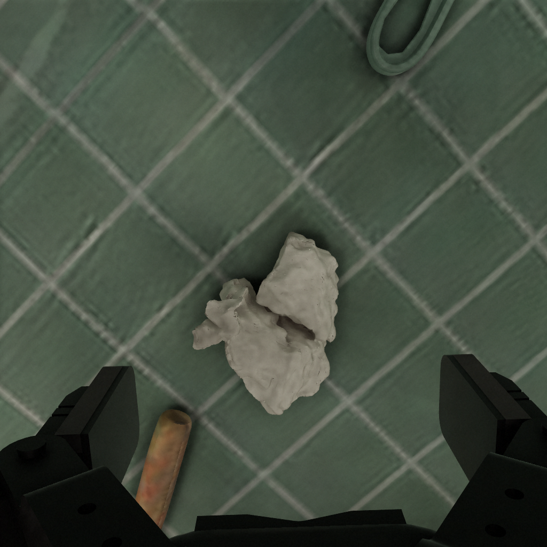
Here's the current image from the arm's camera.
distance from camera to the crumpled tissue at (284, 367), in centimetres? No need to be exact. Return JSON. -> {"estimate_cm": 20}
What's the z-distance of pixel (242, 279) from the camera, in centimetres? No need to be exact. Return JSON. -> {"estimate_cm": 22}
Check which of pixel (107, 78) and pixel (220, 521) is farther from the camera. Return JSON. -> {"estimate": "pixel (107, 78)"}
How far is the wooden stick at (156, 500) to the crumpled tissue at (284, 367), in centimetres? No need to be exact. Return JSON. -> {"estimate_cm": 8}
Can you tell how far the wooden stick at (156, 500) is from the camera, in centimetres? No need to be exact. Return JSON. -> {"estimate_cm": 23}
